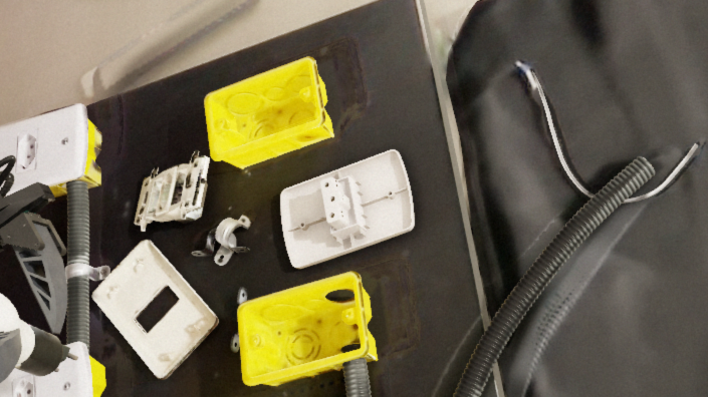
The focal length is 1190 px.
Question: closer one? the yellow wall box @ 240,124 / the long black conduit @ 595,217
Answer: the long black conduit

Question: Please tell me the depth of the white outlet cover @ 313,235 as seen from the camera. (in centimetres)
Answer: ~102.8 centimeters

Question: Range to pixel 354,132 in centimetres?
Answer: ~105.3 centimeters

